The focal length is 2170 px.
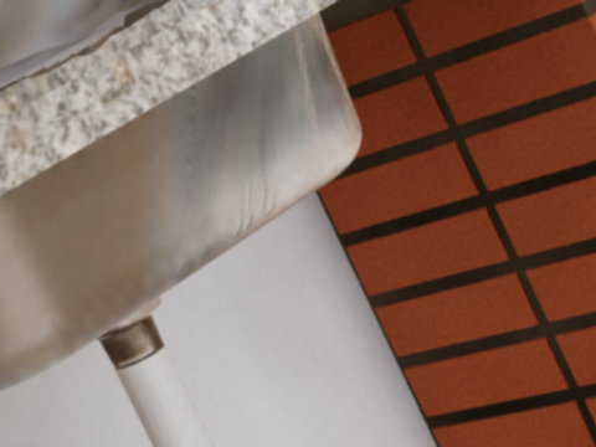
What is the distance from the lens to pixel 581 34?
197.2cm

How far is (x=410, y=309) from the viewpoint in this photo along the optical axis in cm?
224.0

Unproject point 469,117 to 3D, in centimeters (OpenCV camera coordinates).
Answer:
(16.5, -10.2, 208.9)

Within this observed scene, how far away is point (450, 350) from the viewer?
223.7cm

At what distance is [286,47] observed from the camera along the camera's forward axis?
159.1 centimetres

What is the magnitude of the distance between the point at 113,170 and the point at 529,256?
760 millimetres

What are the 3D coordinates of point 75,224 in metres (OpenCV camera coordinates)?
(-0.146, 0.000, 1.419)

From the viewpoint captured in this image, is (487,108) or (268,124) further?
(487,108)

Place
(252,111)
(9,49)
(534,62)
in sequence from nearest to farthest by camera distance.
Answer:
(9,49), (252,111), (534,62)

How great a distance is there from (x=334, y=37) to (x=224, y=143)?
639 millimetres

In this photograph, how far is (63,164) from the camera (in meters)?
1.419

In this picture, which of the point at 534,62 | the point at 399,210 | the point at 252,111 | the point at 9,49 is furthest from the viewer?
the point at 399,210

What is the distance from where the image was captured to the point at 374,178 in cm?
219.5

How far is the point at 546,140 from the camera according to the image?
6.711ft

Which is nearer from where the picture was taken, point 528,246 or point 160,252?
point 160,252

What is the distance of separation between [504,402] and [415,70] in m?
0.363

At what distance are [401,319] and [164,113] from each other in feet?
2.643

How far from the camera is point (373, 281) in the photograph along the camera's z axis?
7.397 ft

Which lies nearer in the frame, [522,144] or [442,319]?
[522,144]

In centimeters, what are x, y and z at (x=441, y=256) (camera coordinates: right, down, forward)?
(14.4, 3.3, 218.4)

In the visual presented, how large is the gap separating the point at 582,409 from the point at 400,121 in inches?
13.37

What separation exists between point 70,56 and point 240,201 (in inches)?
15.01

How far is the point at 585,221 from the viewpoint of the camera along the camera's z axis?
81.00 inches
